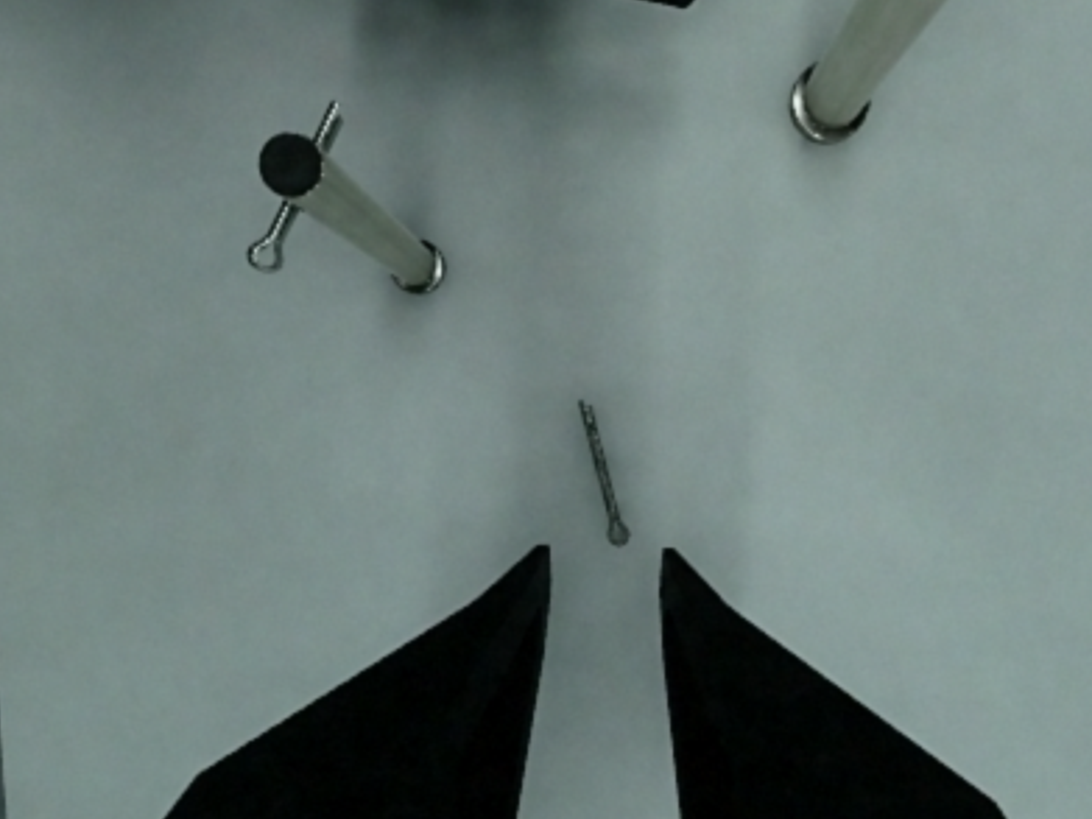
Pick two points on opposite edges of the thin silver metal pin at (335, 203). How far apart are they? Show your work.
Real size ~ 6.2 cm
Opposite edges: (265, 143), (435, 289)
Size in pixels = sqrt((435 - 265)**2 + (289 - 143)**2) = 224 px
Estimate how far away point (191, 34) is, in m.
0.154
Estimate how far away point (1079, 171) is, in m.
0.154
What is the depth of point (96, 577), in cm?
16.3
